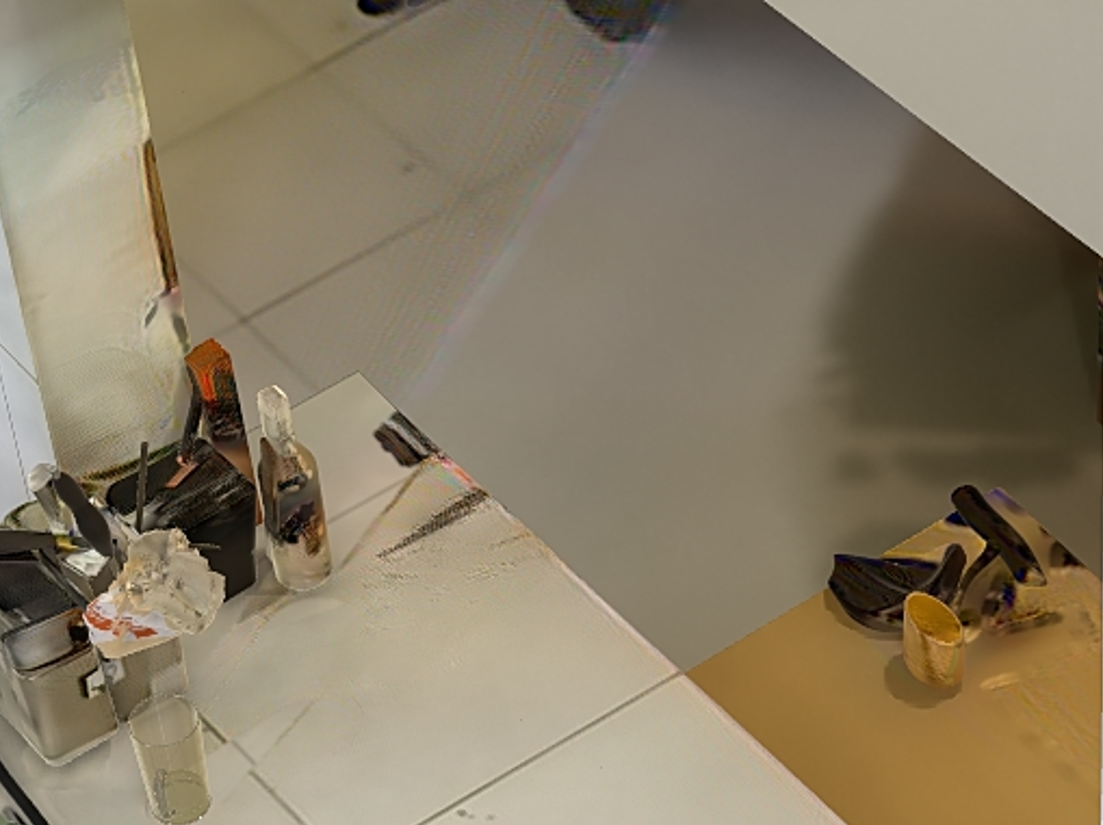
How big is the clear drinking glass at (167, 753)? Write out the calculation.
Physical size ~ 13.2 cm
Edge pixels: (160, 693), (176, 824)
Size in pixels = sqrt((176 - 160)**2 + (824 - 693)**2) = 132 px
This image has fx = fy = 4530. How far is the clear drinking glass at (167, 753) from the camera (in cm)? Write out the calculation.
Depth = focal length * physical size / size in pixels = 4530 * 13.2 / 132 = 453.0 cm
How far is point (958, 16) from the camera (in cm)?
256.5
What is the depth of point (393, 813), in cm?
434.7
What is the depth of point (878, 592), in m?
4.739
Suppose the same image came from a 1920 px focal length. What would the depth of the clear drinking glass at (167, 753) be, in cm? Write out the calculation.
Depth = focal length * physical size / size in pixels = 1920 * 13.2 / 132 = 192.0 cm
